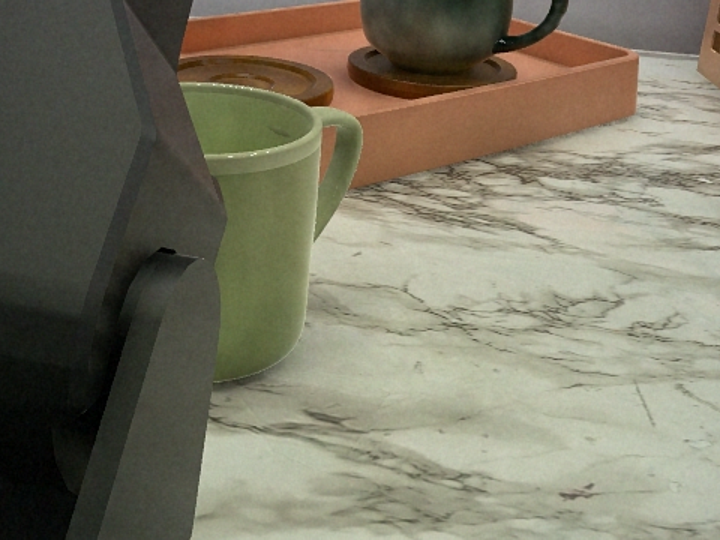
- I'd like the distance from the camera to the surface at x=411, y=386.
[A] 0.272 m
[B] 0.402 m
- [B]
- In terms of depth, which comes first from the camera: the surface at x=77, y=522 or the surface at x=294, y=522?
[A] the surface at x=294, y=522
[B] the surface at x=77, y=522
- [B]
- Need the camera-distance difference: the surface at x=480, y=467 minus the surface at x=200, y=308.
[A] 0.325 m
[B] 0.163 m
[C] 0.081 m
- [B]
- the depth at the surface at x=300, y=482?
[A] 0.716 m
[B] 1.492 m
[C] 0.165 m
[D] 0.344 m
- [D]
